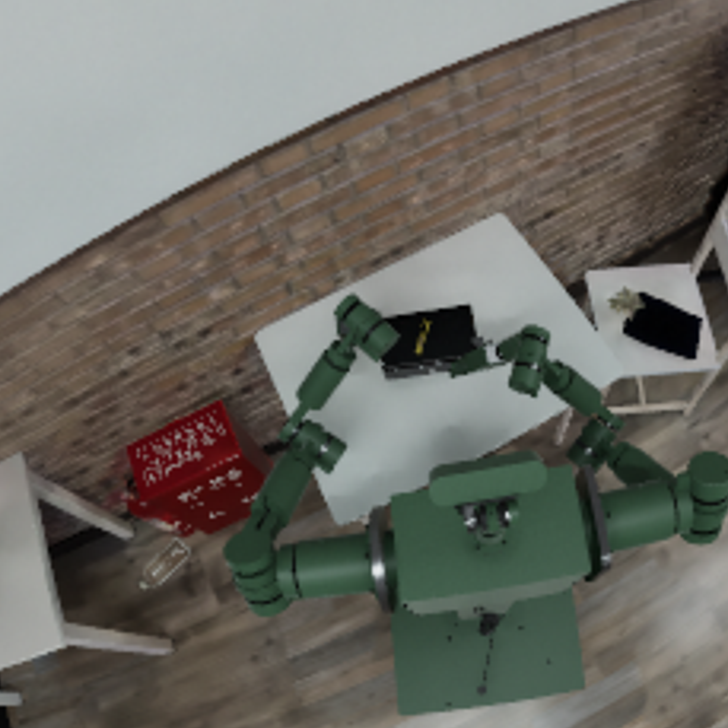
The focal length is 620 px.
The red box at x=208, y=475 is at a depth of 185 cm.
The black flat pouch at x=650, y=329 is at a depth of 186 cm.
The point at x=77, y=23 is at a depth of 73 cm.
